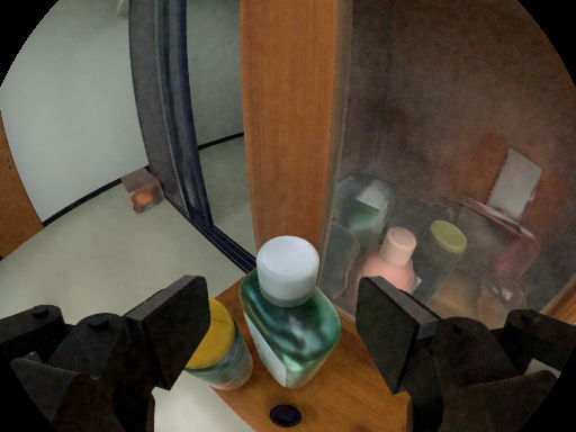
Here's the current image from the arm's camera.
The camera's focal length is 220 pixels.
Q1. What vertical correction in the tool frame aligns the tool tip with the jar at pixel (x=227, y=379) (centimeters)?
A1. Move the gripper 12.3 centimeters down.

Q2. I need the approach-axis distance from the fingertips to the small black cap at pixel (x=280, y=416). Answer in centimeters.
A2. Around 7.3 centimeters forward.

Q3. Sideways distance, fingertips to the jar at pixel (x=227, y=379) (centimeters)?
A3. Looks like 5.3 centimeters left.

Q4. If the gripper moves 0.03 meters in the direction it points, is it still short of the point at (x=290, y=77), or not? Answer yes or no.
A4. yes

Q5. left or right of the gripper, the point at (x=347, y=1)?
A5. Right, judging by the image.

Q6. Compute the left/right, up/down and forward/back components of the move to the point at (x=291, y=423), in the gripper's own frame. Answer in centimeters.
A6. Move 0.6 centimeters right, 17.5 centimeters down and 6.4 centimeters forward.

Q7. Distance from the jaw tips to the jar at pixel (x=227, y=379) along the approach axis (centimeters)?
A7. About 7.8 centimeters along the axis.

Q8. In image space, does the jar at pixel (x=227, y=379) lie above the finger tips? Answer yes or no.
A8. No.

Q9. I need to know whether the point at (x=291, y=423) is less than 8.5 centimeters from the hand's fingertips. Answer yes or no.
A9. no

